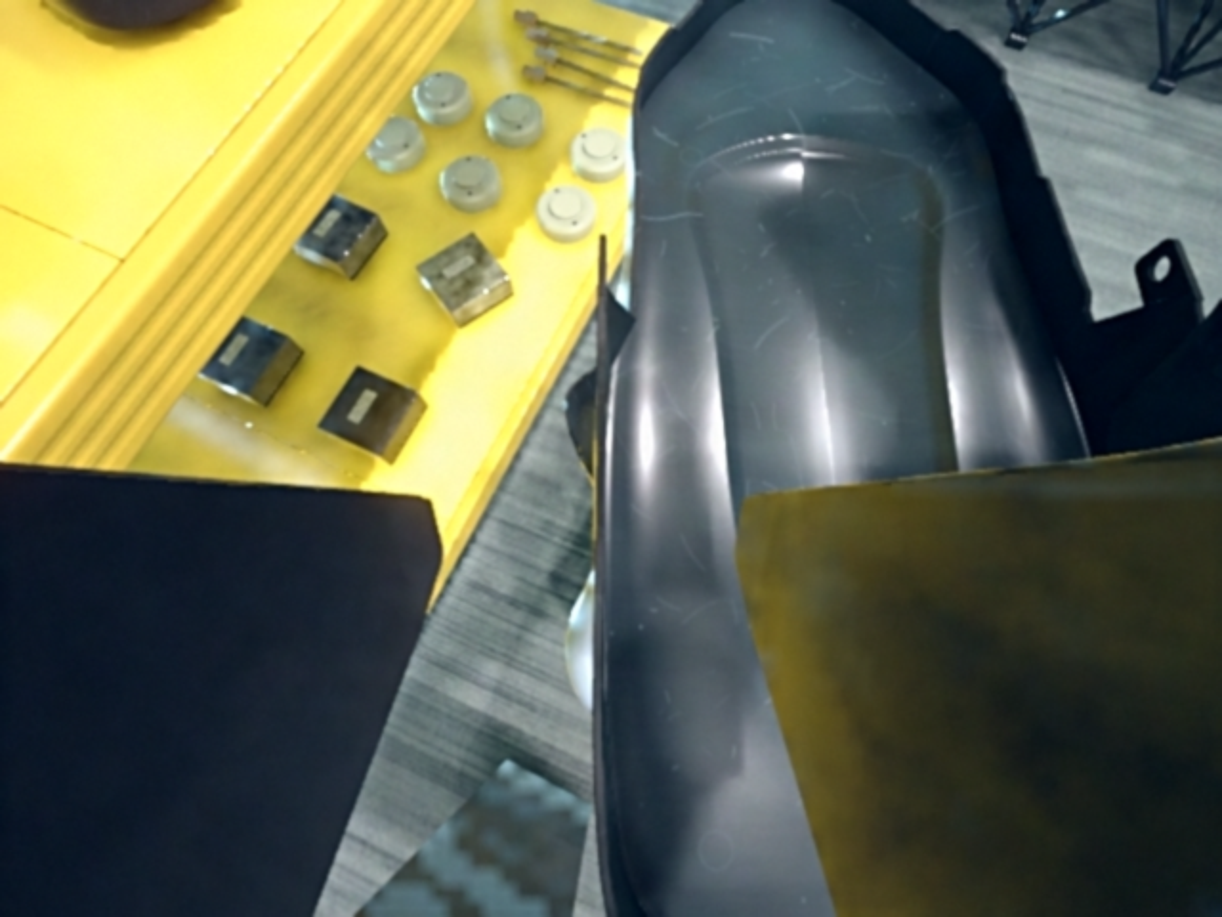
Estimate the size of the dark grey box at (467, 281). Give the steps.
Actual span ~ 10.6 cm
Opposite edges: (445, 248), (487, 311)
Apparent span = sqrt((487 - 445)**2 + (311 - 248)**2) = 76 px
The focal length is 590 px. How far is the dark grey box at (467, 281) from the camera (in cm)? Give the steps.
Depth = focal length * actual span / apparent span = 590 * 10.6 / 76 = 82.3 cm
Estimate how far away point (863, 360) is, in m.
0.19
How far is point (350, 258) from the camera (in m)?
0.86
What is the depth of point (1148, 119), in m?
1.24
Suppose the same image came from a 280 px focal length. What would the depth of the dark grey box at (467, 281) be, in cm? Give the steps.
Depth = focal length * actual span / apparent span = 280 * 10.6 / 76 = 39.1 cm
